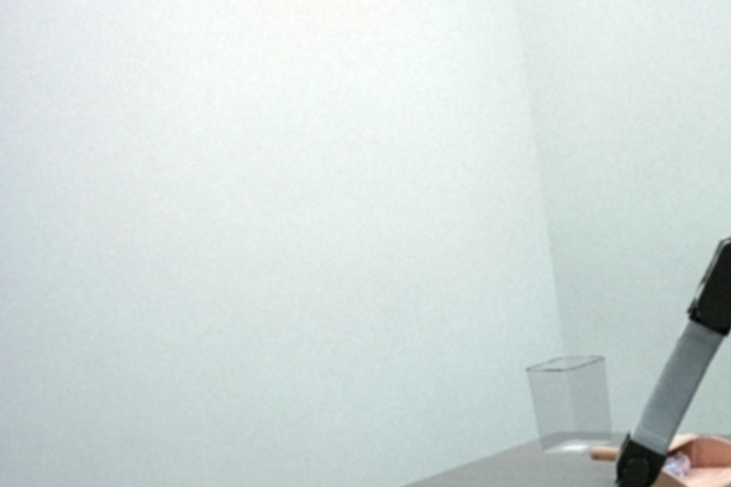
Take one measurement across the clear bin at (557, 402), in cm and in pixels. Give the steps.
Actual size ≈ 13.9 cm
Edges: (534, 410), (608, 402)
Size in the image = √((608 − 534)² + (410 − 402)²) = 74 px
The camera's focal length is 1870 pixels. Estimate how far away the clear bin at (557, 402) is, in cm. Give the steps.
Distance from the camera = focal length × actual size ÷ size in the image = 1870 × 13.9 ÷ 74 = 351.3 cm
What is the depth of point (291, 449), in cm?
423.0
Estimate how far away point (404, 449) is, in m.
4.483
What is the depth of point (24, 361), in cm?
372.6
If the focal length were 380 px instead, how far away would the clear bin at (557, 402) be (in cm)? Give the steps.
Distance from the camera = focal length × actual size ÷ size in the image = 380 × 13.9 ÷ 74 = 71.4 cm
